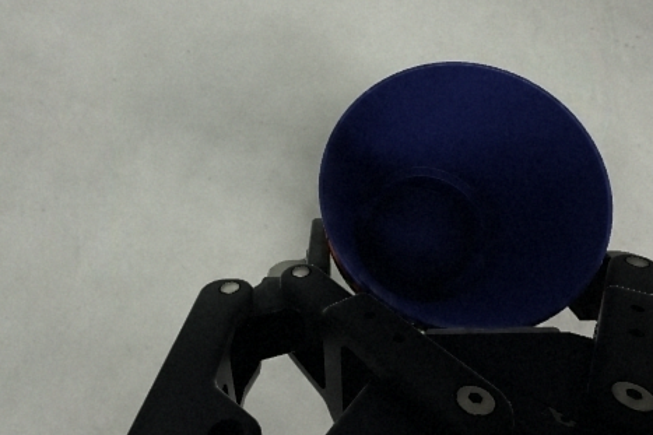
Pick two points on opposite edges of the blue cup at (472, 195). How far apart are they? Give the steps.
True size ≈ 7.9 cm
Endpoints: (318, 195), (612, 195)
Apparent size = 612 - 318 = 294 px
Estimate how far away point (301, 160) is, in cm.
26.4
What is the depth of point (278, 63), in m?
0.288
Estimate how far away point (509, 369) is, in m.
0.082
